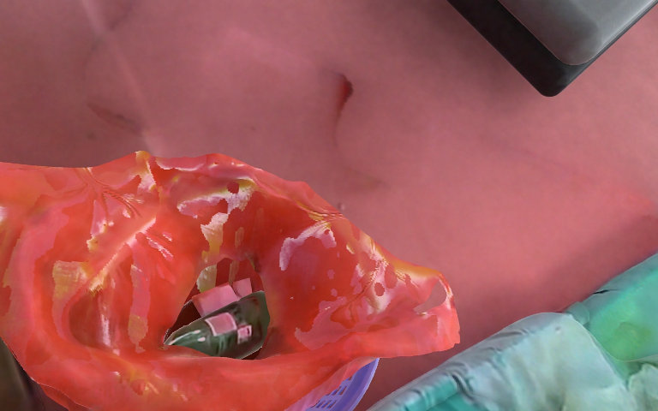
> Camera-to-point at (564,29) range (mm)?
Around 935 millimeters.
> What distance is the point at (86,359) from the camera at (mm)?
397 millimeters, roughly.
> How far off is the point at (347,312) from whoever took this picture (mm)?
That's 526 millimeters.
> Need depth of the point at (118,376) from the camera. Report lengths in mm.
The point at (118,376) sits about 390 millimeters away.
